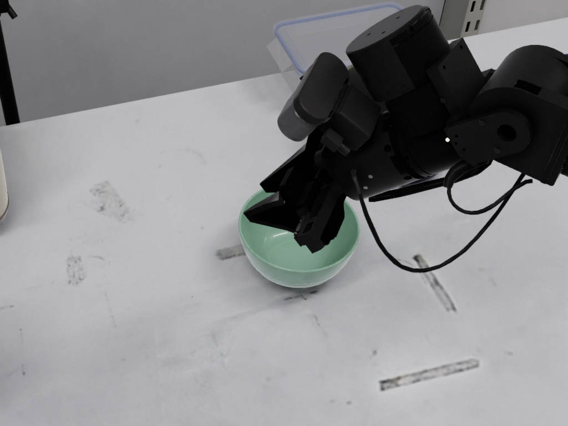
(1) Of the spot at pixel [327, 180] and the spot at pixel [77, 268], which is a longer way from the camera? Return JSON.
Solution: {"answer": "spot at pixel [77, 268]"}
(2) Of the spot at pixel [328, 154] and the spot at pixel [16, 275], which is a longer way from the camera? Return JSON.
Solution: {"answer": "spot at pixel [16, 275]"}
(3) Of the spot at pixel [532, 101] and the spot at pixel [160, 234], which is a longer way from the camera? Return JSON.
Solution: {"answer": "spot at pixel [160, 234]"}
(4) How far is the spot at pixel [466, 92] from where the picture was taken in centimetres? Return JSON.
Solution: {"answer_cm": 62.0}
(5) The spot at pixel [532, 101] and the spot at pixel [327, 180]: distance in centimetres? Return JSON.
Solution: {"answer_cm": 18.5}
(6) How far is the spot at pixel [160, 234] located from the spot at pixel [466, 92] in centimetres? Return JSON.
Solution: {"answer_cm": 49.4}
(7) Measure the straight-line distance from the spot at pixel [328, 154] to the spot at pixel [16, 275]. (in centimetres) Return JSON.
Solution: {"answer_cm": 44.3}
